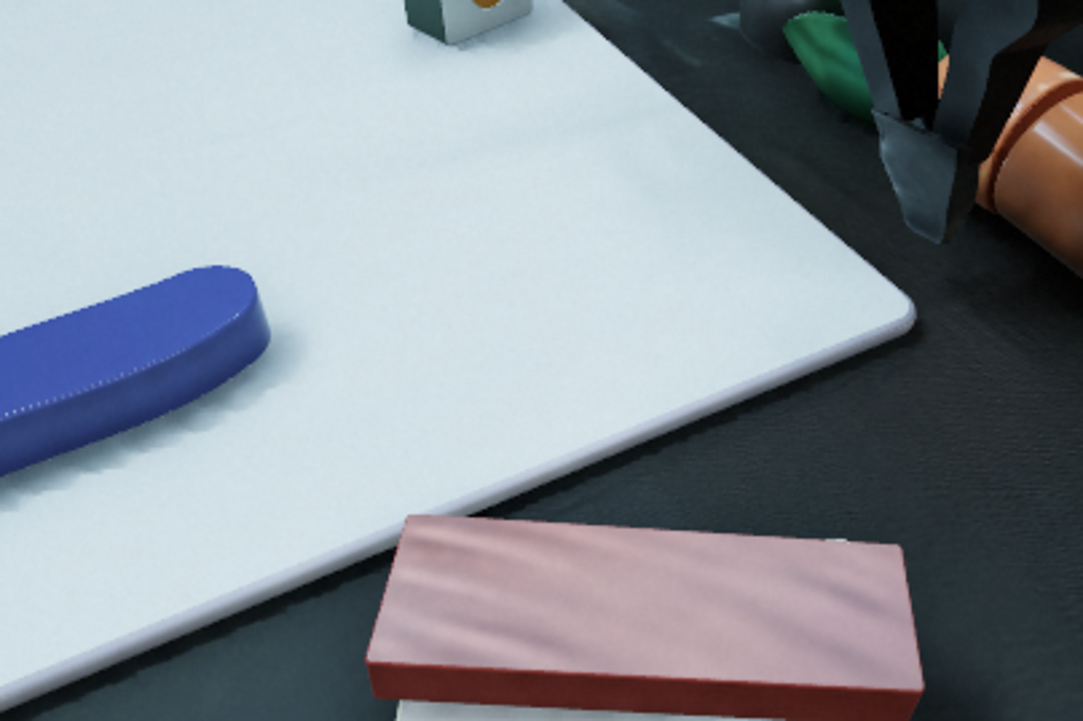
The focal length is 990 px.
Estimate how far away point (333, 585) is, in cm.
17.6
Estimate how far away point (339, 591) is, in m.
0.175
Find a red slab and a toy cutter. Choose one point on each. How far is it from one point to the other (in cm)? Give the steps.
Red slab: pixel (628, 604), depth ≈ 13.9 cm
Toy cutter: pixel (60, 398), depth ≈ 18.0 cm
Gap across the image ≈ 10.8 cm
Depth gap = 18.0 − 13.9 = 4.1 cm
Distance = √(gap across the image² + depth gap²) = √(10.8² + 4.1²) = 11.6 cm
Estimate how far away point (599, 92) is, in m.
0.296
